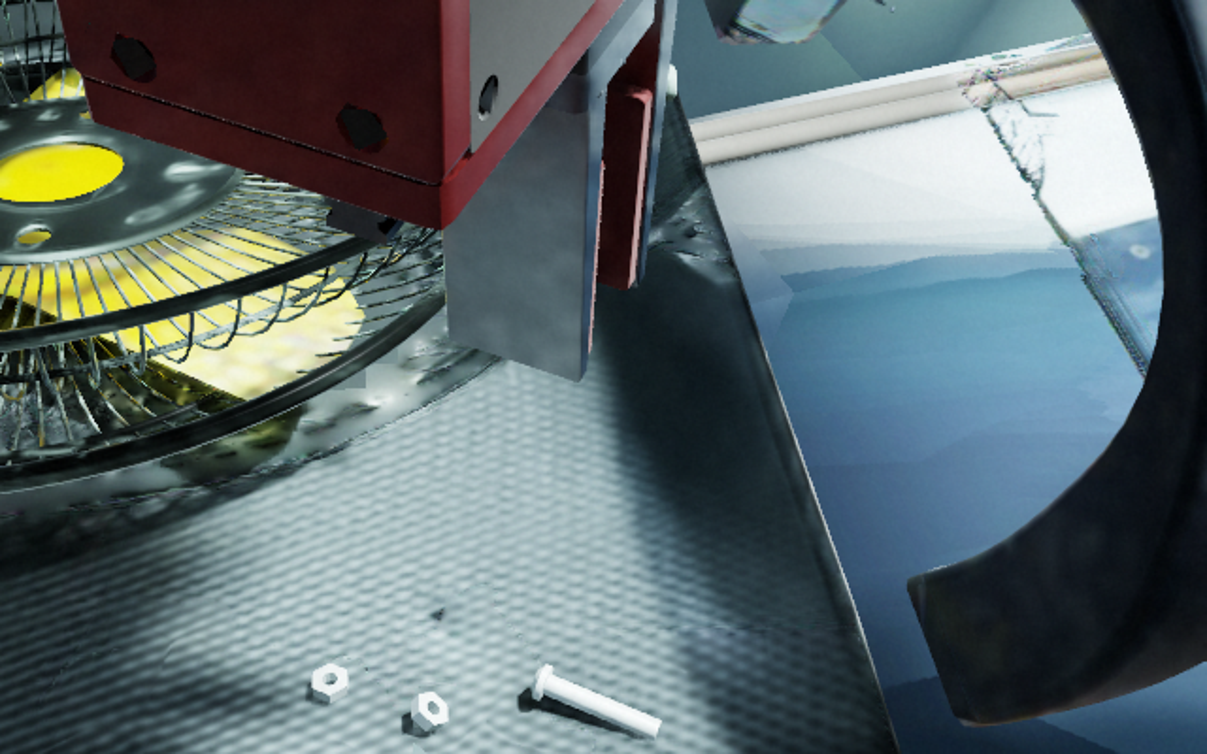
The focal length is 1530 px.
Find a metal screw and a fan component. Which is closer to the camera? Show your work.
Metal screw: at (547, 685), depth ~ 33.3 cm
Fan component: at (168, 187), depth ~ 42.5 cm
Compare the depths: 33.3 < 42.5
Answer: metal screw
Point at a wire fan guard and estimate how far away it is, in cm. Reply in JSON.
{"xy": [16, 468], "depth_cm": 31.9}
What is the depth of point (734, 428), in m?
0.409
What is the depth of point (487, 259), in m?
0.244
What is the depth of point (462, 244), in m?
0.244
